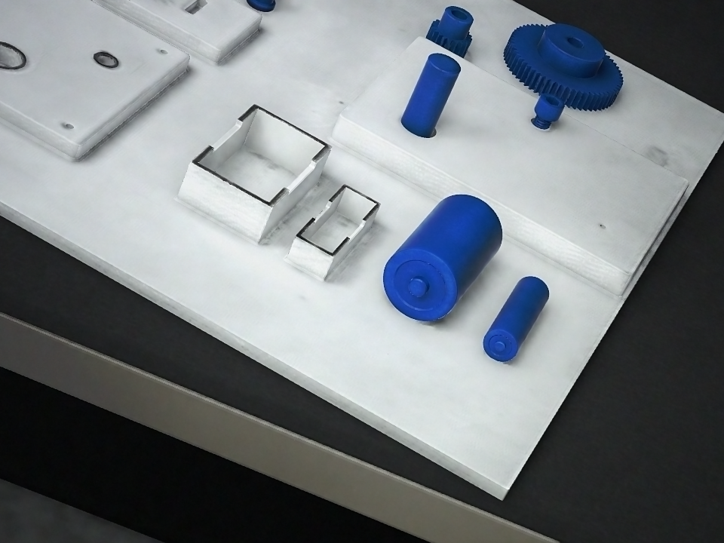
Along the camera's viewing axis, the thin blue rod at (510, 323) is ninety-three centimetres out.
The small blue fastener at (549, 111) has a depth from the camera of one hundred six centimetres.
Between the large blue cylinder at (467, 231) and the large blue gear at (587, 78), the one more in the foreground is the large blue cylinder.
